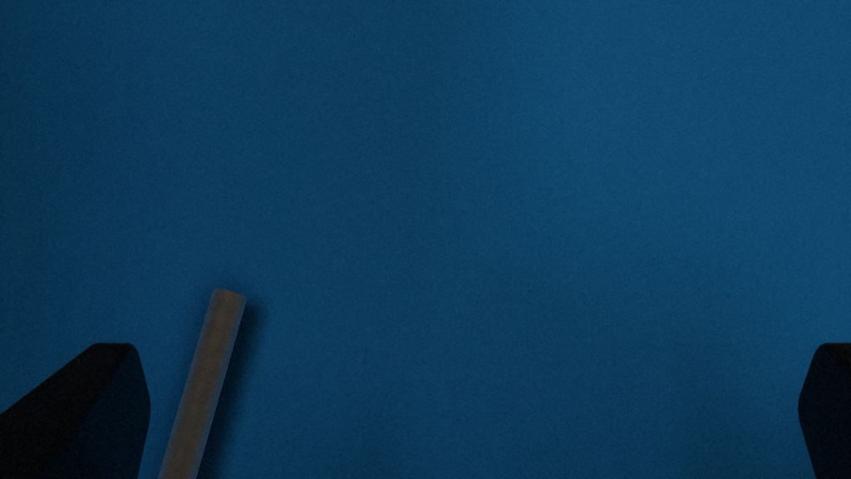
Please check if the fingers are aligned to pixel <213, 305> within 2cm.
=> no
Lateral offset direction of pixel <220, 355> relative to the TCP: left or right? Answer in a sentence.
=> From the hand's current position, pixel <220, 355> is to the left.
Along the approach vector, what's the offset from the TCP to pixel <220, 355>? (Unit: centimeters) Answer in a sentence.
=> The along-axis distance from the fingertips to pixel <220, 355> works out to 3.9cm.
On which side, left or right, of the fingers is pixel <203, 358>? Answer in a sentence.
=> The lateral correction needed for pixel <203, 358> is to the left.
